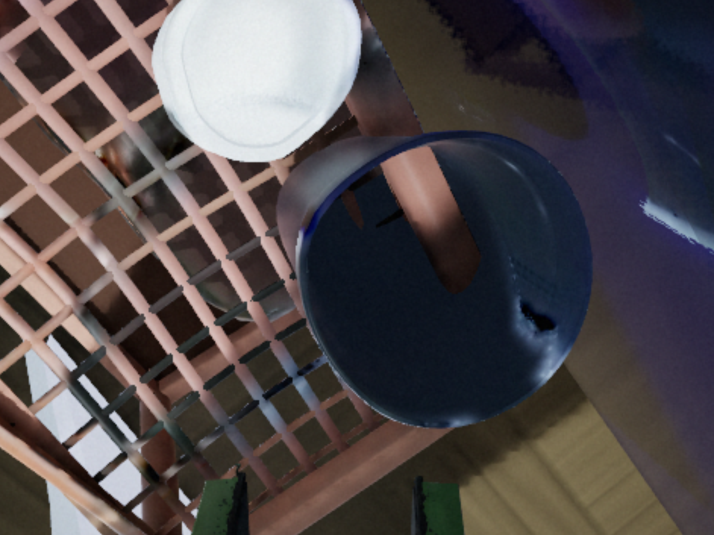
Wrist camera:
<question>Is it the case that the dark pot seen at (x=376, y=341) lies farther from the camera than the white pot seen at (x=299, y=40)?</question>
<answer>Yes.</answer>
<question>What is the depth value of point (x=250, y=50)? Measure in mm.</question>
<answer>Roughly 229 mm.</answer>
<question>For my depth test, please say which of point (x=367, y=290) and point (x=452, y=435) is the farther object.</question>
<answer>Point (x=452, y=435).</answer>
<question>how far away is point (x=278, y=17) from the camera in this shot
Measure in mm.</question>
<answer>Roughly 228 mm.</answer>
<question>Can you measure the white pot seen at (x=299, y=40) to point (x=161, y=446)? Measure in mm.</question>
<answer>Roughly 245 mm.</answer>
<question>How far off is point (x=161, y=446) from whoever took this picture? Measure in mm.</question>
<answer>Roughly 395 mm.</answer>
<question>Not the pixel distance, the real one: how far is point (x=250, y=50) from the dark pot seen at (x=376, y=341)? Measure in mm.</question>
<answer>Roughly 114 mm.</answer>
